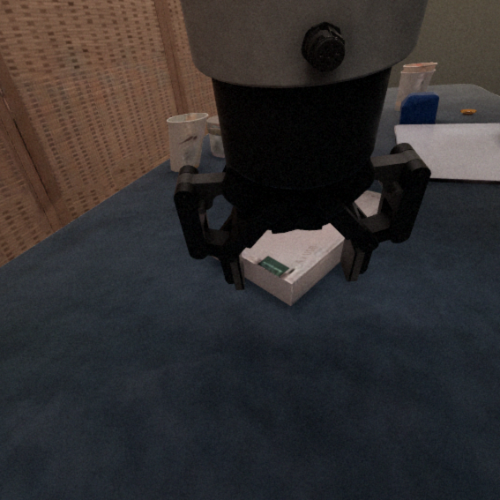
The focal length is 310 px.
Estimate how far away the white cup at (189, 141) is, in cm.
53.8
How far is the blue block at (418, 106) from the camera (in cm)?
61.0
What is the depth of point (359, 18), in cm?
8.4
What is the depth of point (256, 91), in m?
0.108
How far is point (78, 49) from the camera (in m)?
0.765
